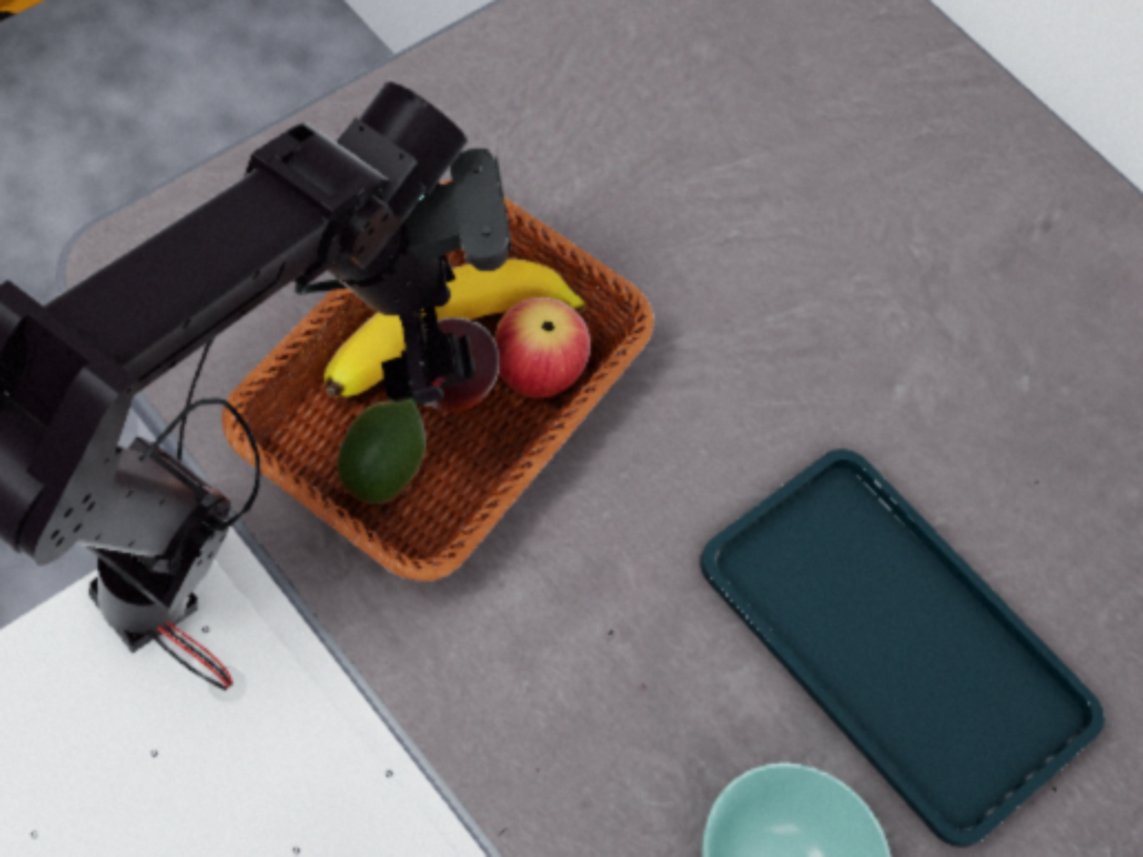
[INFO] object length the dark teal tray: 0.26 metres.
